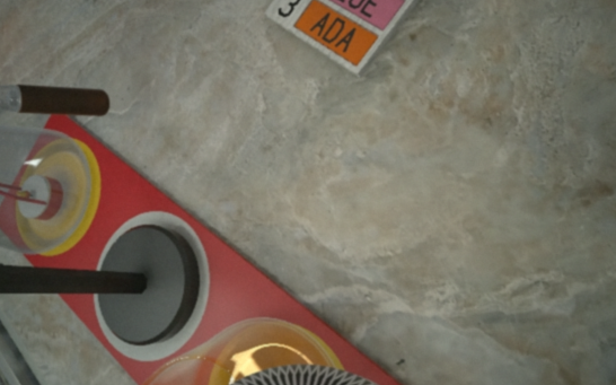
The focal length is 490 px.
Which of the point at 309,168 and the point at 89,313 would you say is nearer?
the point at 309,168

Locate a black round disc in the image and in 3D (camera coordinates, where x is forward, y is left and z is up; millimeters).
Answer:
(154, 281), at (347, 111, -64)

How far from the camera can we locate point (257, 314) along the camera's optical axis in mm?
325

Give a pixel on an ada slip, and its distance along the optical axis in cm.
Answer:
(343, 37), 33.7 cm

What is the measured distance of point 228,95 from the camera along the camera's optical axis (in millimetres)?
376

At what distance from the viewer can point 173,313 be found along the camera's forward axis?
13.21 inches

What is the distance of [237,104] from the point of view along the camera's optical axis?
1.217ft

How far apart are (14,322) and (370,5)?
1.309 ft

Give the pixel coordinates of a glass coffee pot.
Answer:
[44,195]

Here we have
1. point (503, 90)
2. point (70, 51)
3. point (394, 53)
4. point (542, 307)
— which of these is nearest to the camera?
point (542, 307)

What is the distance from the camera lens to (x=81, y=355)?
0.387 metres

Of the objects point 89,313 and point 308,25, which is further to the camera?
point 89,313

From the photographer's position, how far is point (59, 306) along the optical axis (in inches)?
16.00

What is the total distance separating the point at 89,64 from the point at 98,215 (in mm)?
147

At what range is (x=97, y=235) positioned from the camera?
39.7 cm

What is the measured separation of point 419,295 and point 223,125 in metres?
0.190

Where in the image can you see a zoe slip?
[371,0]

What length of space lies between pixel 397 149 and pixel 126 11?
0.290 metres

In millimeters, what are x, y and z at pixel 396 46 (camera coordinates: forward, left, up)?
(327, -59, 97)

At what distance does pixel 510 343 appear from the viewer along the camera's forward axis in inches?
10.49

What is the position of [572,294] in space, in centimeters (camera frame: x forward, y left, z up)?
(25.9, -13.9, -5.4)
